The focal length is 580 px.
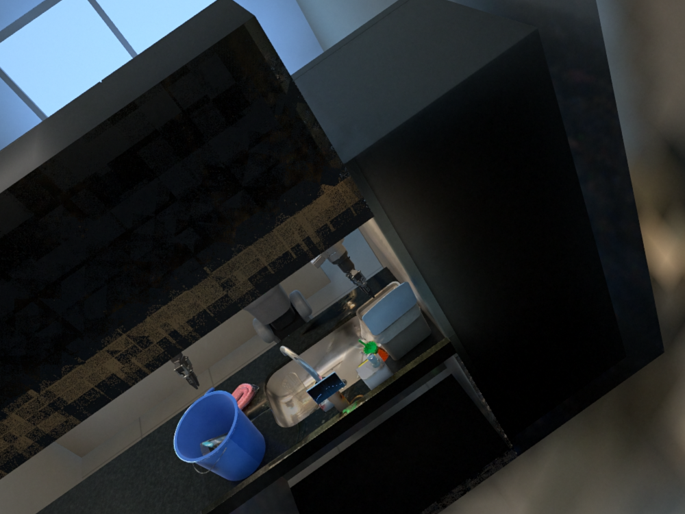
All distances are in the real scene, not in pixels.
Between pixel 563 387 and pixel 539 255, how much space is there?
2.816 feet

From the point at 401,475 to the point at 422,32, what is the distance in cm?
200.6

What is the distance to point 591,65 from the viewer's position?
6.062 feet

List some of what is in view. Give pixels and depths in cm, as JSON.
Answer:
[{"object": "trash bin liner", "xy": [384, 335], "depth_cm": 217.2}, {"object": "dark rectangular panel", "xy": [331, 380], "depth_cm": 202.0}, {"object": "blue bucket", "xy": [242, 456], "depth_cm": 217.6}, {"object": "grey soap dispenser", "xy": [369, 377], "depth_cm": 211.7}, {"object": "clear drinking glass", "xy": [300, 391], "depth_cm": 250.3}, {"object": "grey trash bin", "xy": [399, 307], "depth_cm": 211.4}]

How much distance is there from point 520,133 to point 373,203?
536mm

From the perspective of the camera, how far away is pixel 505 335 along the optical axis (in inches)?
93.49

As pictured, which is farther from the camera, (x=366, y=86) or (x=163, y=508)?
(x=163, y=508)

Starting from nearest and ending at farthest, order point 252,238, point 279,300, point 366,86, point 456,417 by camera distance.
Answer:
point 252,238, point 366,86, point 279,300, point 456,417

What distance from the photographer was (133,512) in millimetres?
2396

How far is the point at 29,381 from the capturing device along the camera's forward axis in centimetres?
158.6

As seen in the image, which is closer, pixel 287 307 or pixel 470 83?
pixel 470 83

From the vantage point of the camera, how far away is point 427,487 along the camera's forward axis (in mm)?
2737

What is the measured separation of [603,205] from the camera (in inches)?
93.23

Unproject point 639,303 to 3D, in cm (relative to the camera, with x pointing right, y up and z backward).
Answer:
(134.7, -21.0, -265.9)

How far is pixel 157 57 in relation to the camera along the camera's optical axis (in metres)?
1.473

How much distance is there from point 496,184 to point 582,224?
0.483 metres

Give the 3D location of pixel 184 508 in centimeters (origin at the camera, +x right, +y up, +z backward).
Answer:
(-61.8, -98.3, -228.9)

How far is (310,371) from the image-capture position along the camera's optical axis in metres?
2.092
